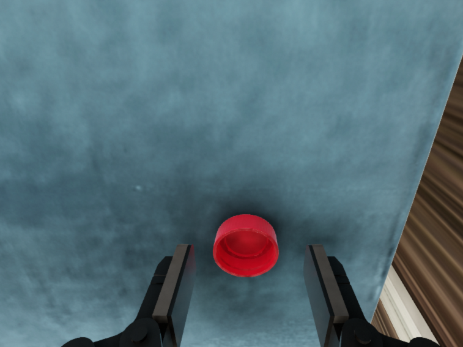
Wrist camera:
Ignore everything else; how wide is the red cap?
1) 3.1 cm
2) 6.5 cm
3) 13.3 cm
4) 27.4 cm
1
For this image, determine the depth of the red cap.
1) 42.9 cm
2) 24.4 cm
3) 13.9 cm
3
